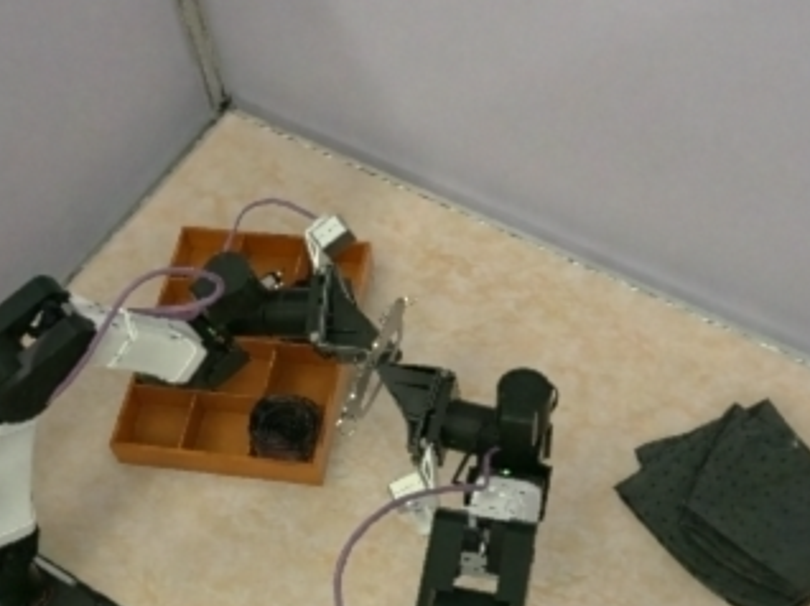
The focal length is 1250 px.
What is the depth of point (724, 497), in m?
1.453
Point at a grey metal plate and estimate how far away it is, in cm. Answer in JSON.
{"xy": [360, 383], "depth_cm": 132.9}
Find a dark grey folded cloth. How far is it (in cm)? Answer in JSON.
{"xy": [742, 548], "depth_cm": 140.2}
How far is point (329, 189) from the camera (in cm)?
181.6
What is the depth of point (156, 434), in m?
1.607
